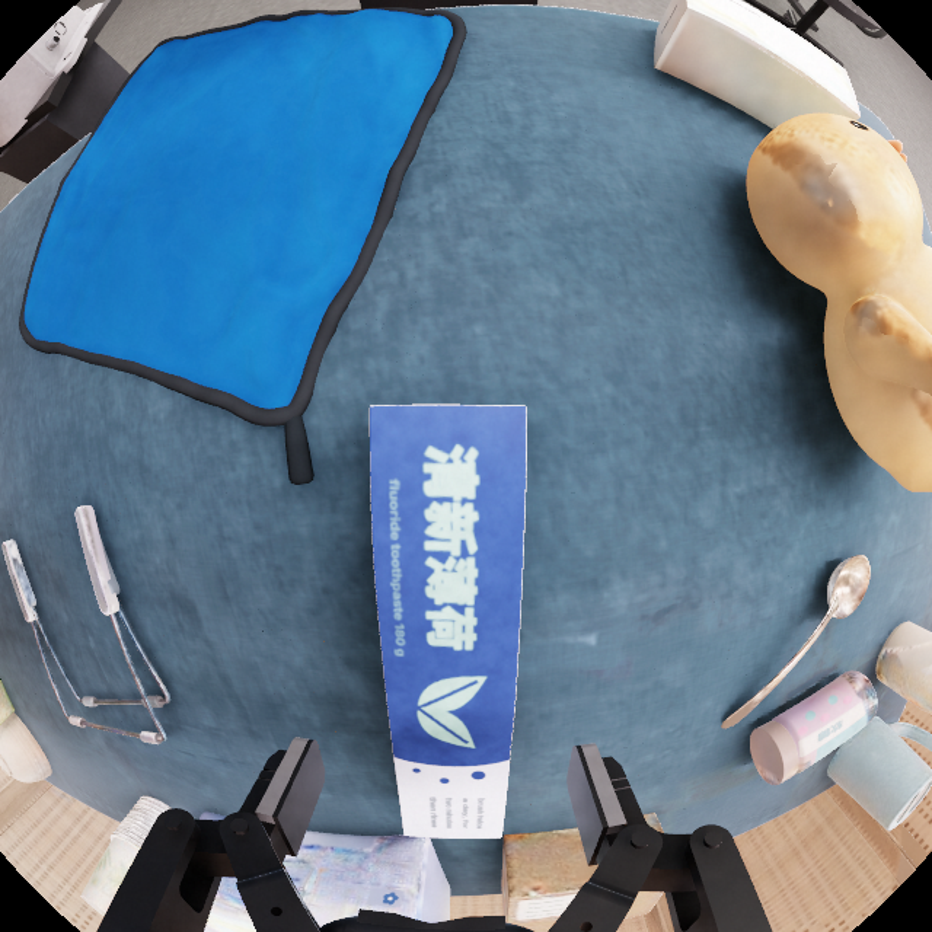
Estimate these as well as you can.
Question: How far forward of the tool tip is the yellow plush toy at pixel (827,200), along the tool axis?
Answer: 0.8 centimeters

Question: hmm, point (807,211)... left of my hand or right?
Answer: right

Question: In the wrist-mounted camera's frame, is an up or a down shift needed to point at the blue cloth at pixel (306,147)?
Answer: up

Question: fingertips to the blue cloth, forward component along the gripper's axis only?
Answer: 7.7 centimeters

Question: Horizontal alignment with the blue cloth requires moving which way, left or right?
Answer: left

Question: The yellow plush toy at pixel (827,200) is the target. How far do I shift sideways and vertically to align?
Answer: 16.0 centimeters to the right / 21.1 centimeters up

